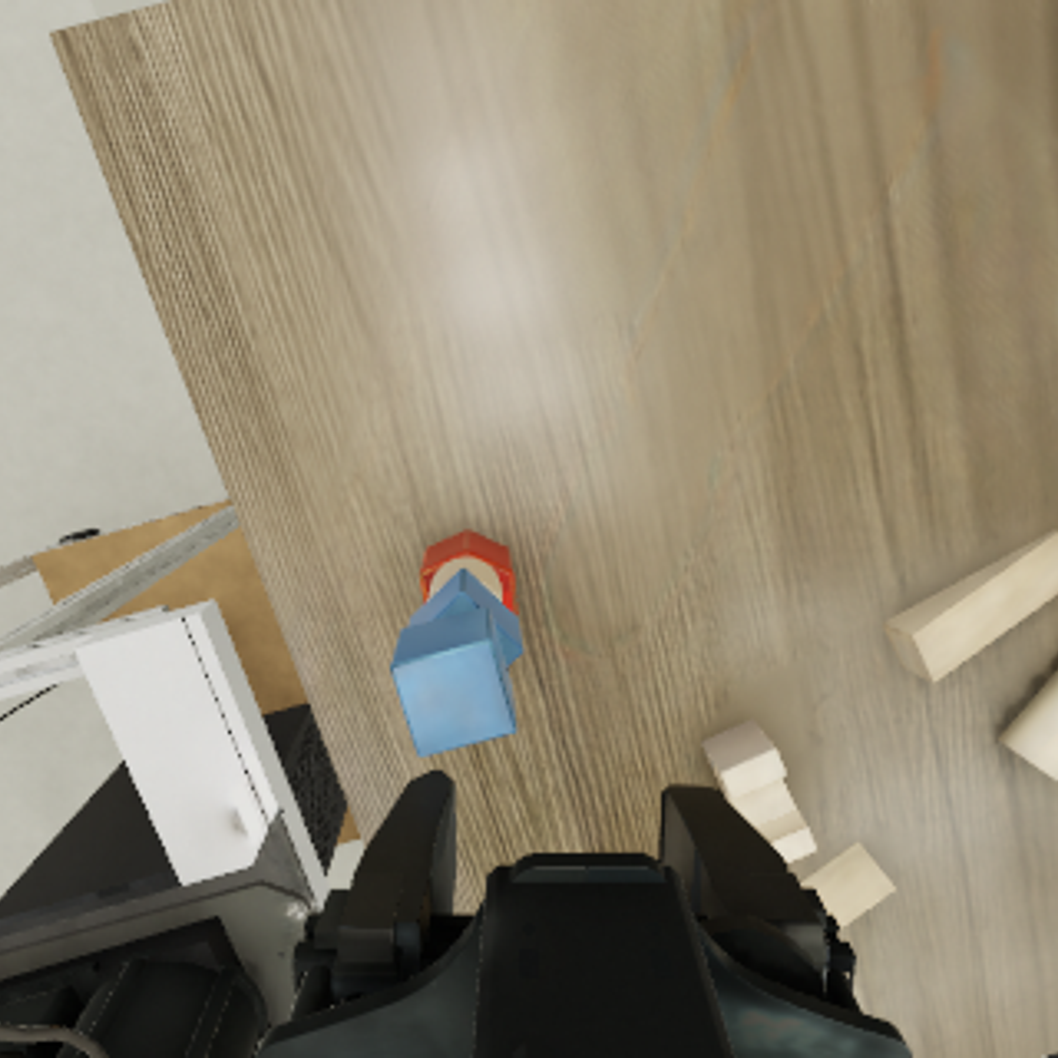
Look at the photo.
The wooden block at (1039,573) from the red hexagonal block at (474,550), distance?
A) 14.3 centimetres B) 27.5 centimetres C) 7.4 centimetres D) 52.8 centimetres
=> B
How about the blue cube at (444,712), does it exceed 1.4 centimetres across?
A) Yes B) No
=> A
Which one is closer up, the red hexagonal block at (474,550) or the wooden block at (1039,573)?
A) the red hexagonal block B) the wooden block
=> A
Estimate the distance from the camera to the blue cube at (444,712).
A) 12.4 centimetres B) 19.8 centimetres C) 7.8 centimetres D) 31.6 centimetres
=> B
